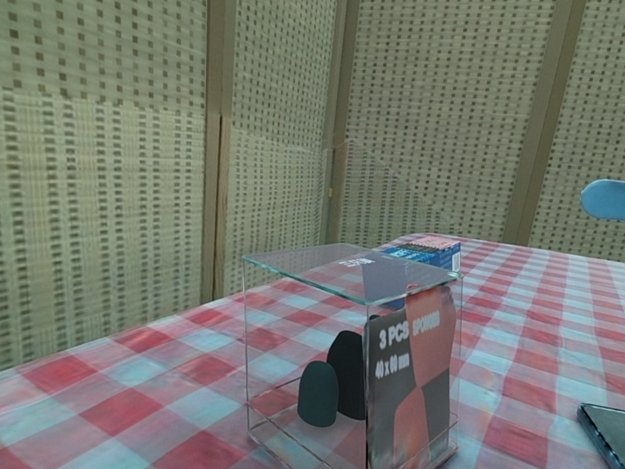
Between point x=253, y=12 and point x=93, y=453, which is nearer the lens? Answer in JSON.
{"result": "point x=93, y=453"}
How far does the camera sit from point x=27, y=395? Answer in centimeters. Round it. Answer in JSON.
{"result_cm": 23}
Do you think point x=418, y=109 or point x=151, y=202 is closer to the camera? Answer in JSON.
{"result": "point x=151, y=202"}
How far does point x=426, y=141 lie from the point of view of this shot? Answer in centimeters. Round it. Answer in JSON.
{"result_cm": 106}
